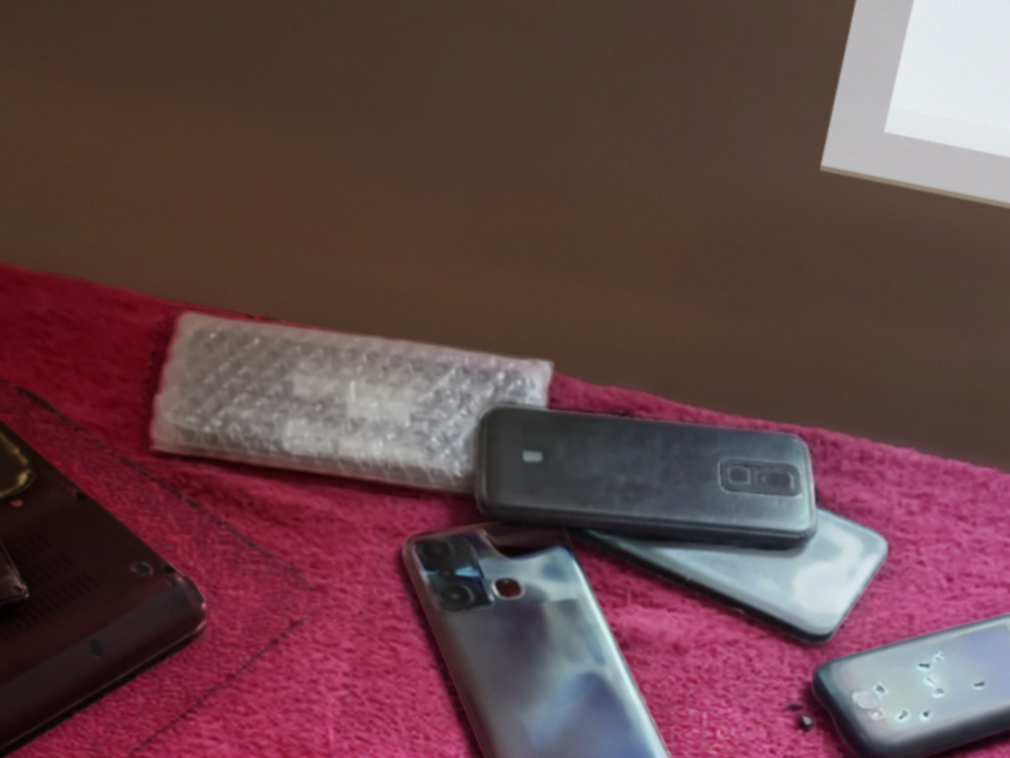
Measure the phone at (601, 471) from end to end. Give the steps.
Actual span ≈ 15.5 cm
Opposite edges: (476, 460), (814, 490)
Span in the image = √((814 − 476)² + (490 − 460)²) = 339 px
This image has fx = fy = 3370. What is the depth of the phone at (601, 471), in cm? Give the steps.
Depth = focal length × actual span / span in the image = 3370 × 15.5 / 339 = 154.1 cm
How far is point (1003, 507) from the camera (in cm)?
157.9
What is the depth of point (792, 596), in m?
1.50
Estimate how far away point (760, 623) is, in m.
1.50
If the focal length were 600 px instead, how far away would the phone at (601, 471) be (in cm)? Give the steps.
Depth = focal length × actual span / span in the image = 600 × 15.5 / 339 = 27.4 cm
